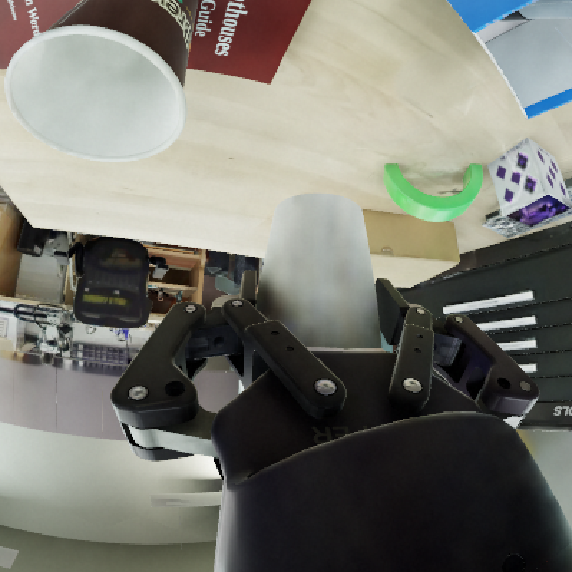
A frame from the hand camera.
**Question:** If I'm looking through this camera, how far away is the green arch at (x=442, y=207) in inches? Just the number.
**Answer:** 13.4

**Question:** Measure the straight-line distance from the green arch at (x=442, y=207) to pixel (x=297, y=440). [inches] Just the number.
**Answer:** 14.3

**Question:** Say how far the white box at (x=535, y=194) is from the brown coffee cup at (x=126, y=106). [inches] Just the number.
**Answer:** 16.3

